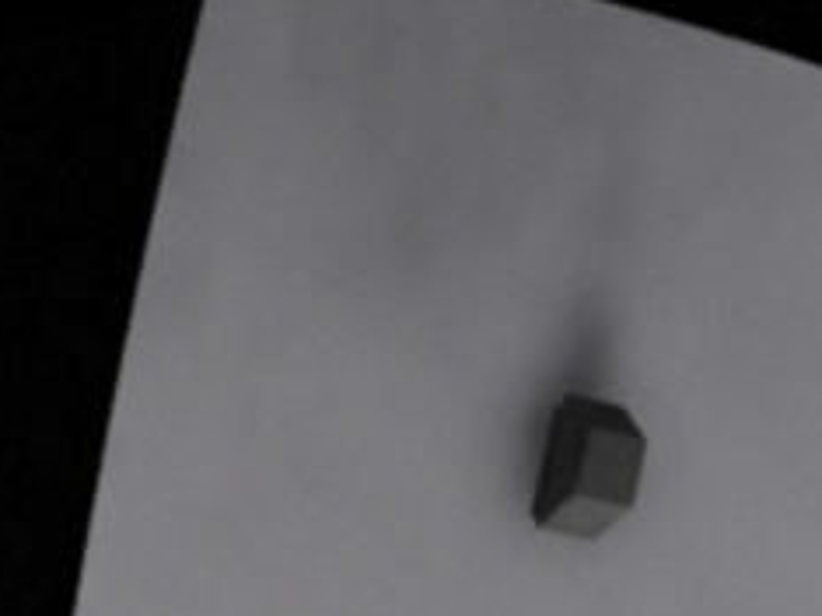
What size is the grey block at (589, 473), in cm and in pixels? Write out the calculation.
Physical size: about 2.0 cm
Opposite edges: (576, 534), (606, 402)
Size in the image = sqrt((606 - 576)^2 + (534 - 402)^2) = 135 px
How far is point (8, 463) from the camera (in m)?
0.159
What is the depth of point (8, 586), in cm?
15.8
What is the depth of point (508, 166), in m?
0.157
